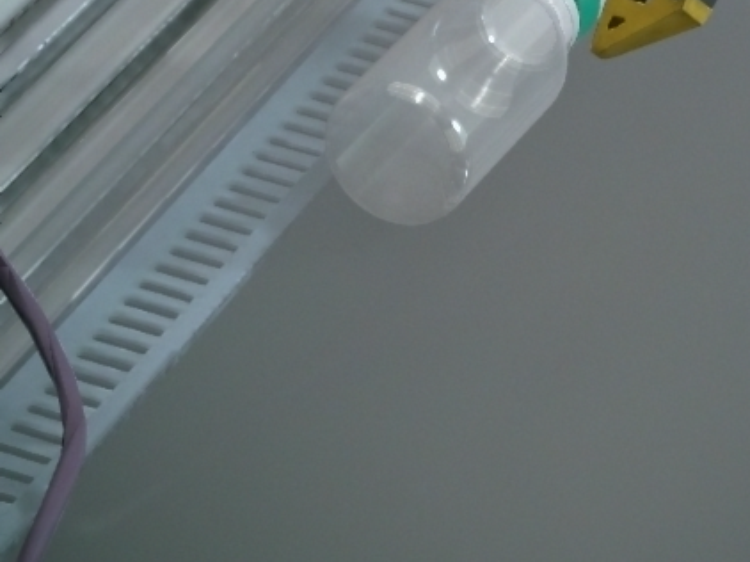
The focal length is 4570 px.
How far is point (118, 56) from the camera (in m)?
1.555
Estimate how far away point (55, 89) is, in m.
1.532
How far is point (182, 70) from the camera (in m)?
1.550
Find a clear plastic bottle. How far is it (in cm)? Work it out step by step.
Pixel: (446, 91)
Edges: (395, 42), (505, 152)
Apparent size = √((505 − 395)² + (152 − 42)²) = 156 px
Actual size ≈ 5.0 cm
Distance = focal length × actual size / apparent size = 4570 × 5.0 / 156 = 146.5 cm
